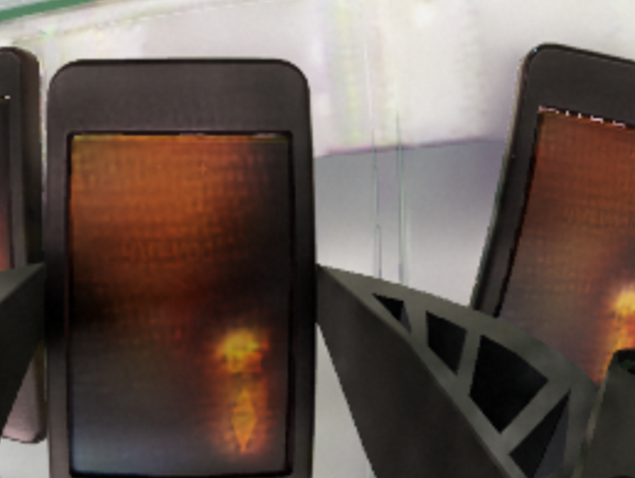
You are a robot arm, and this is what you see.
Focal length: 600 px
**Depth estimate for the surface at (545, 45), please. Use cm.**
Estimated at 13 centimetres.

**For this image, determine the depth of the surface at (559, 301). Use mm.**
The depth is 140 millimetres.

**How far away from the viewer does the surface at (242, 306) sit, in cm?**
Maybe 12 centimetres.

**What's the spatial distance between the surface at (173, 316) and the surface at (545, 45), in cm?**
That's roughly 10 centimetres.

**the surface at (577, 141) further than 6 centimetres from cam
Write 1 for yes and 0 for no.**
1

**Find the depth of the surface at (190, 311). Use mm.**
It's about 114 millimetres away.

